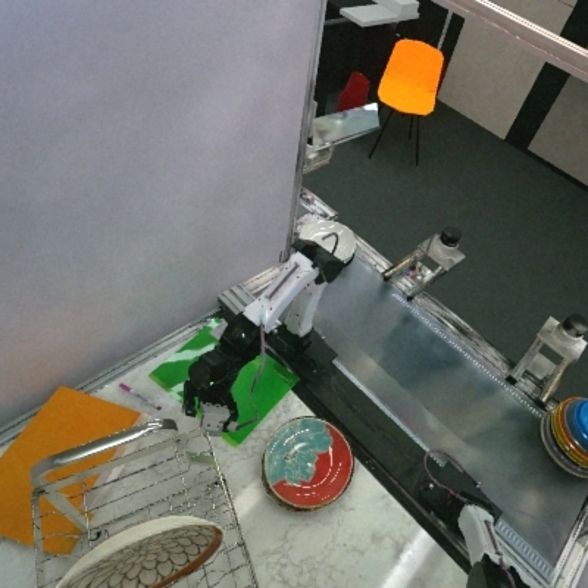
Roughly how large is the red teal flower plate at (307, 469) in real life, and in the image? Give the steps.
Actual size ≈ 21.6 cm
Opposite edges: (308, 417), (308, 508)
Size in the image = 508 - 417 = 91 px
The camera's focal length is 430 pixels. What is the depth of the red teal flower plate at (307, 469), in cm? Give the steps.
Distance from the camera = focal length × actual size / size in the image = 430 × 21.6 / 91 = 102.1 cm
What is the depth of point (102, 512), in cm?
92.7
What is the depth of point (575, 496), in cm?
118.2
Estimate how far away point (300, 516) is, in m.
1.006
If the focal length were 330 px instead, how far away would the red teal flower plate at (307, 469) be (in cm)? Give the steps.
Distance from the camera = focal length × actual size / size in the image = 330 × 21.6 / 91 = 78.3 cm
